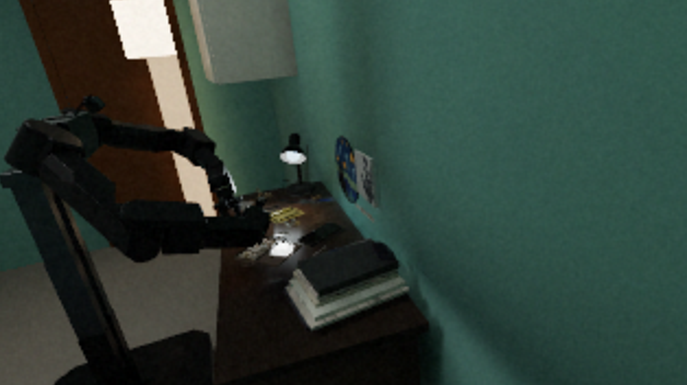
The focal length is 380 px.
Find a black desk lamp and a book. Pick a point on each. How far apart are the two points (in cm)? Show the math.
Black desk lamp: at (287, 156), depth: about 169.8 cm
Book: at (342, 270), depth: about 97.9 cm
Offset across the image: about 46.3 cm
Depth offset = 169.8 - 97.9 = 71.9 cm
Distance = sqrt(offset across the image^2 + depth offset^2) = sqrt(46.3^2 + 71.9^2) = 85.5 cm
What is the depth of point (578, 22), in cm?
42.8
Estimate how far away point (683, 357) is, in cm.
39.2
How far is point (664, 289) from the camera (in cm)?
39.7
